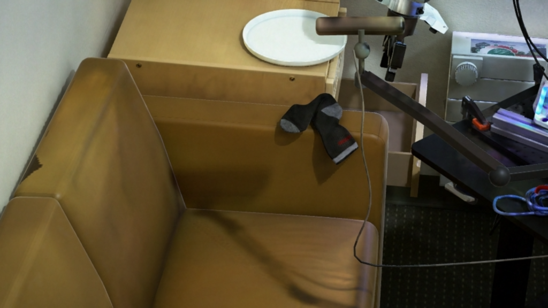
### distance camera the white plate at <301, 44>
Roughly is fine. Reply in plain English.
I'd estimate 3.8 m.

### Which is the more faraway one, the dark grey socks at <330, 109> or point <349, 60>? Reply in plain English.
Point <349, 60>.

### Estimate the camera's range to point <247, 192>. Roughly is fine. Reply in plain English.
About 3.7 m from the camera.

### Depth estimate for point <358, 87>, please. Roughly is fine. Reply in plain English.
Roughly 3.0 m.

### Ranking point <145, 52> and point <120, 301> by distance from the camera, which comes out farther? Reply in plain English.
I think point <145, 52>.

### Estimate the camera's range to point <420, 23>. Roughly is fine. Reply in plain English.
Approximately 4.1 m.

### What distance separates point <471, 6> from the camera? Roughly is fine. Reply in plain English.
4.1 m from the camera.

